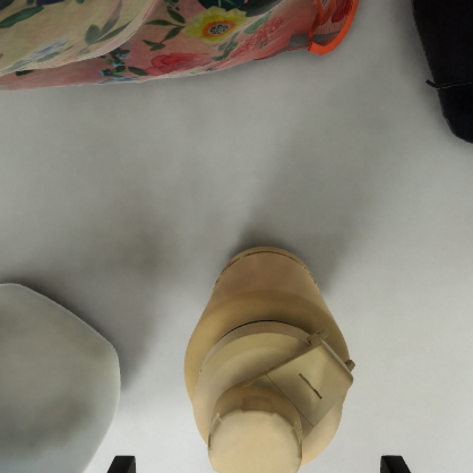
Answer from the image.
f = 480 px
1. Estimate the left/right move needed to align the gripper with the point at column 216, row 452. Tell me briefly.
My estimate is 16 mm to the left.
2. Along the tool's pointing axis, how far past the tip is the point at column 216, row 452? Tell me briefly.
Still 15 mm.
